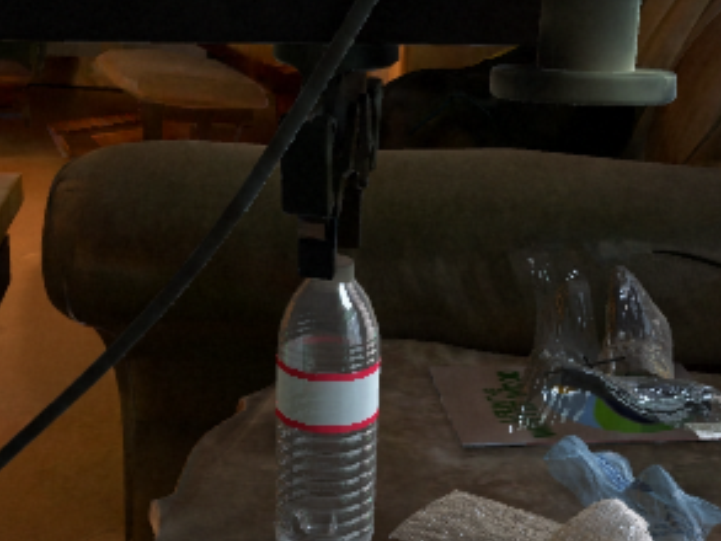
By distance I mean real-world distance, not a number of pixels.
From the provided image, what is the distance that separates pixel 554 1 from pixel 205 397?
120.1 centimetres

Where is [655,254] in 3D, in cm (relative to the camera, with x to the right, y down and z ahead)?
(26.0, -1.4, 114.7)

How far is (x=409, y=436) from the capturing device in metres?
1.018

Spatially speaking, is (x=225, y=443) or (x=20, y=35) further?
(x=225, y=443)

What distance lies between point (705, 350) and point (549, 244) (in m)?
0.165

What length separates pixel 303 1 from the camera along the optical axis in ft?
1.036

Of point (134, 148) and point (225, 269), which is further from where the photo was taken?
point (134, 148)

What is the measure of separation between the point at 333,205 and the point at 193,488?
0.295 m

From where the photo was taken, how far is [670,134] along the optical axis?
4.553 feet

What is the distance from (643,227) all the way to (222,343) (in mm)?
478

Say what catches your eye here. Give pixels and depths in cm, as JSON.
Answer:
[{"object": "clear plastic packaging", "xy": [685, 406], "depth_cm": 96.8}, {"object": "flat bubble wrap", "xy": [473, 537], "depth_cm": 85.1}, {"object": "crumpled plastic wrapper", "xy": [611, 480], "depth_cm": 91.9}, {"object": "water bottle", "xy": [343, 414], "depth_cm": 78.9}]

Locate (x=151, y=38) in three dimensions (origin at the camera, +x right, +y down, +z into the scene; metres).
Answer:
(-0.051, -0.057, 0.316)

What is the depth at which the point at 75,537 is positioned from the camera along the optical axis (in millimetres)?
1932

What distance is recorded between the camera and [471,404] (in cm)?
106.8

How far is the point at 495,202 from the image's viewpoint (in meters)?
1.207

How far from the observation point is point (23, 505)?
202.3 centimetres

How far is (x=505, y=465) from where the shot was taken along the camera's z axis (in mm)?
975
